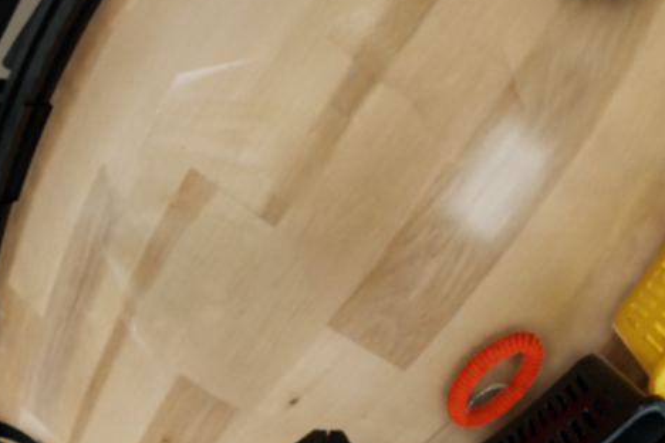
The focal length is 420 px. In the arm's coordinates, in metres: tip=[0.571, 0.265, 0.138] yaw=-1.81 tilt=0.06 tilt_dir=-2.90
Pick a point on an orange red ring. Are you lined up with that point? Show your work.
Orange red ring: pixel (509, 345)
Where the gripper would land: (342, 299)
Offset right in the picture ≈ 0.077 m
Offset up in the picture ≈ -0.022 m
Picture right, in the arm's axes = (cos(yaw), sin(yaw)) = (cos(-1.81), sin(-1.81)) = (-0.237, -0.972)
Picture up, in the arm's axes = (-sin(yaw), cos(yaw)) = (0.972, -0.237)
Move = offset right × picture right + offset up × picture up = 0.077 × (-0.237, -0.972) + (-0.022) × (0.972, -0.237) = (-0.040, -0.070) m
Goal = tip + move = (0.571, 0.265) + (-0.040, -0.070) = (0.531, 0.195) m
Length of the move = √((-0.040)² + (-0.070)²) = 0.081 m
Lined up (within 0.02 m)? 0.081 ≥ 0.02, so no
